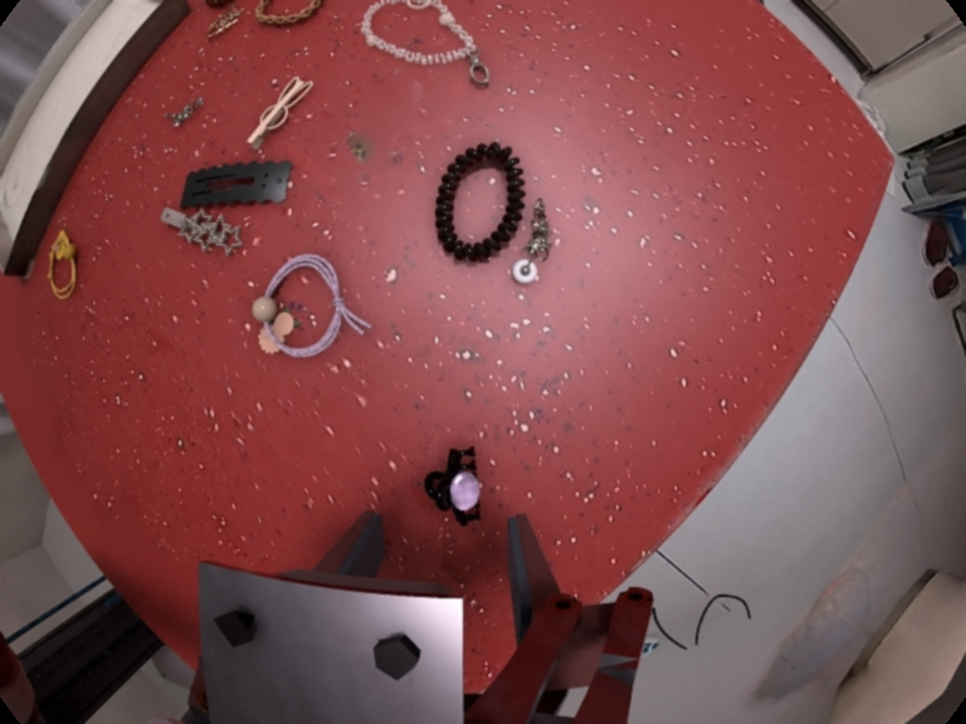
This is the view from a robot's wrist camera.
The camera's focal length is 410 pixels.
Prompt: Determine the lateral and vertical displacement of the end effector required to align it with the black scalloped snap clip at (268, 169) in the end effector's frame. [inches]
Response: left 4.4 inches, up 7.2 inches

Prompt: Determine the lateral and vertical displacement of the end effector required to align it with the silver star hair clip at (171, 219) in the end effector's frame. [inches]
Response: left 7.3 inches, up 6.3 inches

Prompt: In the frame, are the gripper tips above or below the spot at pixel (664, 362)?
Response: below

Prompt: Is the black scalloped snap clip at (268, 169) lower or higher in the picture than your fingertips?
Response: higher

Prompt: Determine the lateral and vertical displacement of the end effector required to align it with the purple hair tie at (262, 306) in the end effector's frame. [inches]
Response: left 4.0 inches, up 3.8 inches

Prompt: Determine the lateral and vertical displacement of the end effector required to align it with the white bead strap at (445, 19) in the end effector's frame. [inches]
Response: left 0.3 inches, up 11.2 inches

